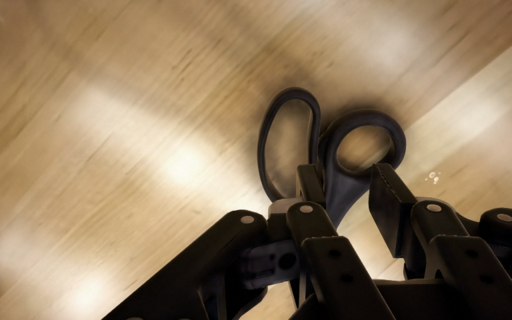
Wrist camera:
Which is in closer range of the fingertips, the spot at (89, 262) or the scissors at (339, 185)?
scissors
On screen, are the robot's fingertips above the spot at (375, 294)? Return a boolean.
true
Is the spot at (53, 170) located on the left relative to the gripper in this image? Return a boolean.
true
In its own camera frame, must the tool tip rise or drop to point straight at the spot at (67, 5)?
up
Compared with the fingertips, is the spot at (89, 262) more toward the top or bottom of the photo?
bottom
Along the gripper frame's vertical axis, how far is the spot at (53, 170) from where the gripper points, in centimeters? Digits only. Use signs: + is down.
1.1
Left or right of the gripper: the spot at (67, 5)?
left
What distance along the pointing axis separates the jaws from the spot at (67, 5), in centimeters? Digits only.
3.7
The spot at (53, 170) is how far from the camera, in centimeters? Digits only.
20.9
